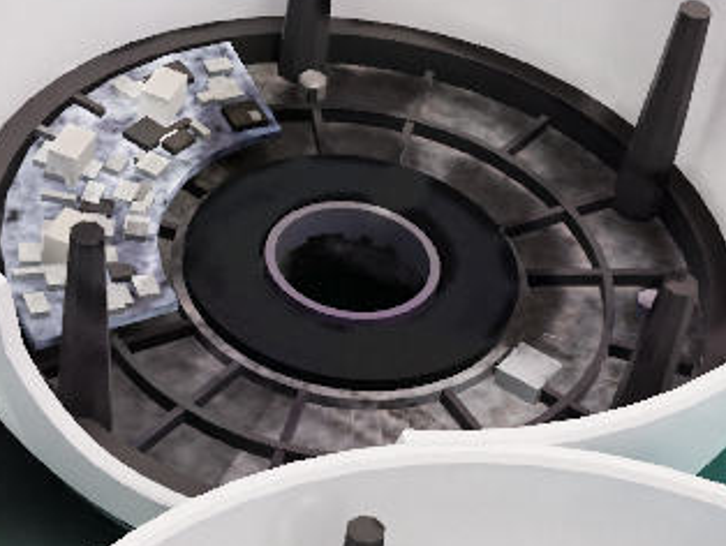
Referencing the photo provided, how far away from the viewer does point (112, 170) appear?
37.4cm

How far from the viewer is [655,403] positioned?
1.044 ft

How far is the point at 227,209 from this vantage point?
0.375 metres

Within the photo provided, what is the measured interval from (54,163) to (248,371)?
1.54 inches

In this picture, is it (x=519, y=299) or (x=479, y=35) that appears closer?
(x=519, y=299)

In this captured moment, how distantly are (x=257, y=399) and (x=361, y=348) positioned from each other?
0.015 m

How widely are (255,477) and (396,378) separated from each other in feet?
0.183

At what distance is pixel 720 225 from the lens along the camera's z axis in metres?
0.385

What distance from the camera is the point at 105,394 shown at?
1.118 ft

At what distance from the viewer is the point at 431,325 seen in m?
0.364

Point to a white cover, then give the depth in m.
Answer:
(195, 244), 0.370 m

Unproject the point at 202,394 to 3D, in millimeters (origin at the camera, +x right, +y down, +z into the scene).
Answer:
(-20, 15, 352)

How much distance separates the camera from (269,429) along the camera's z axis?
0.351 m

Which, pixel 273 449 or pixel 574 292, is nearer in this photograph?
pixel 273 449

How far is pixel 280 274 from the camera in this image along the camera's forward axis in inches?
14.42

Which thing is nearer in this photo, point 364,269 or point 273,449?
point 273,449

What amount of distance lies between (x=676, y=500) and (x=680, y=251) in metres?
0.080

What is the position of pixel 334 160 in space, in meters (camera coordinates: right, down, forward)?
(-0.004, -0.015, 0.386)
